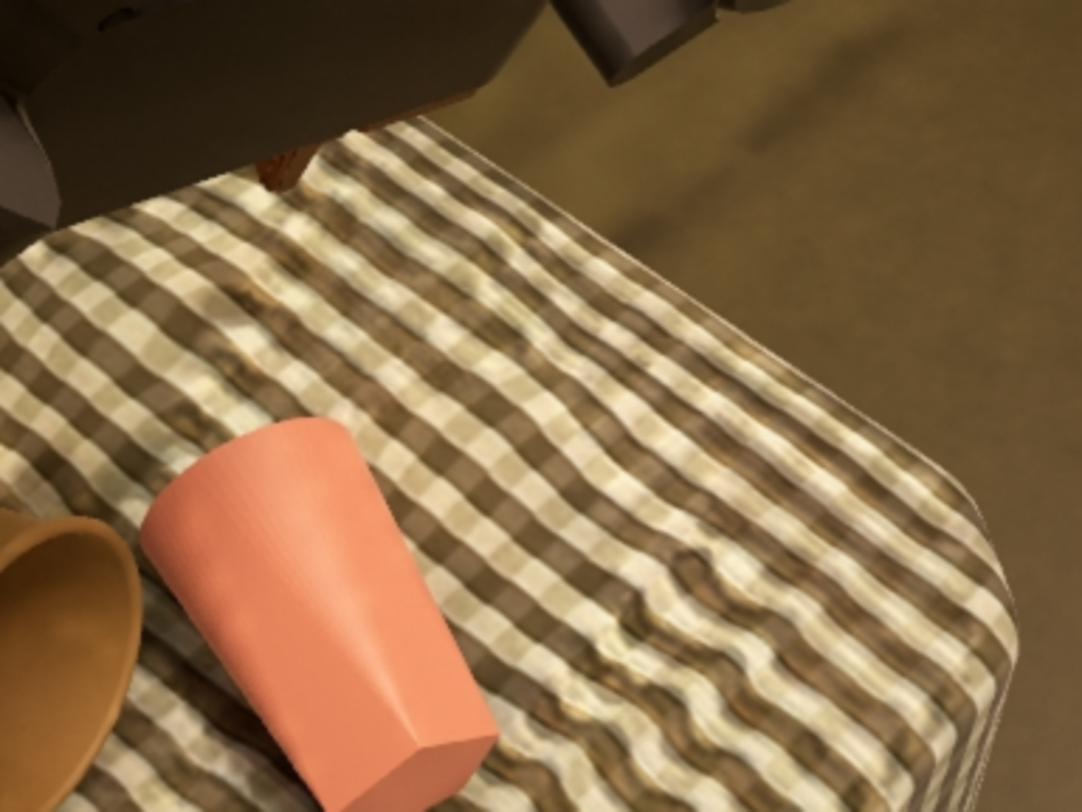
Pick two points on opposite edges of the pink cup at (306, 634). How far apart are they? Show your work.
Actual size ≈ 5.6 cm
Edges: (230, 673), (422, 577)
Size in pixels = √((422 - 230)² + (673 - 577)²) = 215 px
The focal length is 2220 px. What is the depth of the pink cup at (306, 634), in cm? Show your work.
Distance from the camera = focal length × actual size / size in pixels = 2220 × 5.6 / 215 = 57.8 cm
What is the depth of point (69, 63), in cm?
31.7
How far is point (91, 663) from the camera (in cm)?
61.3
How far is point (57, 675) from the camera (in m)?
0.615
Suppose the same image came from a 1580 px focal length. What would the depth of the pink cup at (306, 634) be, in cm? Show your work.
Distance from the camera = focal length × actual size / size in pixels = 1580 × 5.6 / 215 = 41.2 cm
